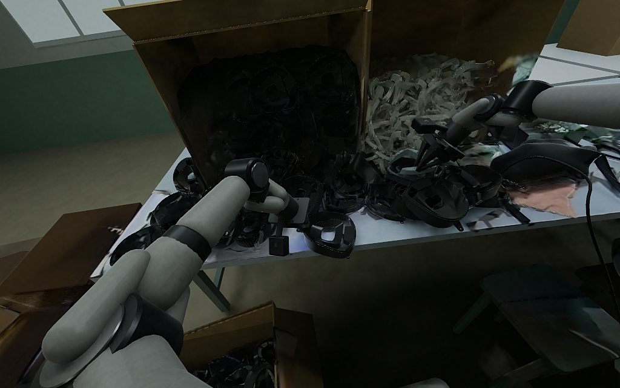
Prompt: distance camera the green stool at pixel (576,344)
Use a full sentence.
Response: The green stool at pixel (576,344) sits 0.629 meters from the camera.

Prompt: Camera distance of the spot at (22,284)? Use a full sentence.
Response: Looking through the camera, the spot at (22,284) is about 1.018 meters away.

Prompt: How far is the spot at (476,148) to the green stool at pixel (576,344)? Use a full sentence.
Response: The real-world distance between the spot at (476,148) and the green stool at pixel (576,344) is approximately 0.644 meters.

Prompt: the depth at the spot at (476,148)? Use a full sentence.
Response: From the viewpoint of this photo, the spot at (476,148) is 0.827 meters away.

Prompt: Which of these two is further from the camera: the spot at (221,170), the spot at (494,319)? Use a full sentence.
Response: Out of the spot at (221,170) and the spot at (494,319), the one further from the camera is the spot at (494,319).

Prompt: How far from the camera would you say the spot at (404,33) is? Use a full sentence.
Response: From the viewpoint of this photo, the spot at (404,33) is 0.978 meters away.

